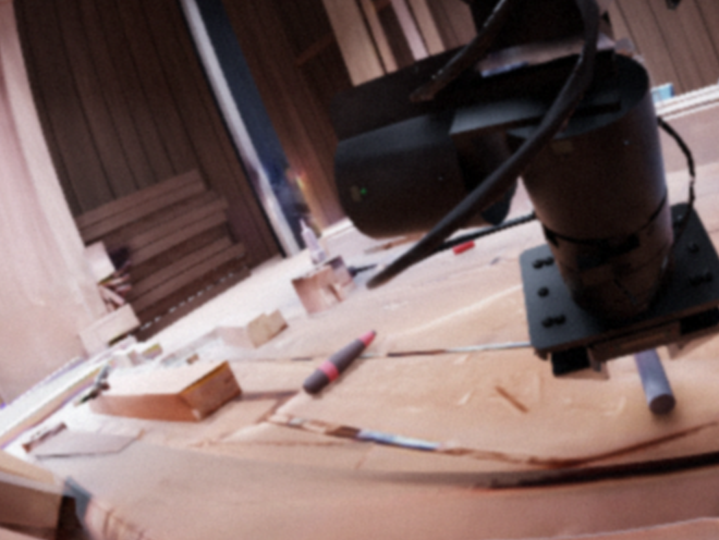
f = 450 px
(1) Please give distance of the point at (575, 241) from the screwdriver handle at pixel (318, 383). Use cm.
Solution: 46.0
(2) Please give distance of the point at (535, 306) from the point at (405, 95). Use cm.
Solution: 12.0
(3) Please give distance of the point at (392, 187) from the point at (359, 202). Use cm.
Solution: 1.8
(4) Please give distance of the point at (601, 119) from the point at (575, 130). Use cm.
Solution: 0.9
(5) Which one is deeper in the image, the point at (535, 306) or the screwdriver handle at pixel (318, 383)?
Solution: screwdriver handle at pixel (318, 383)
(6) the camera and the point at (601, 119) less than 20 centimetres apart? (Y/N)
Solution: Y
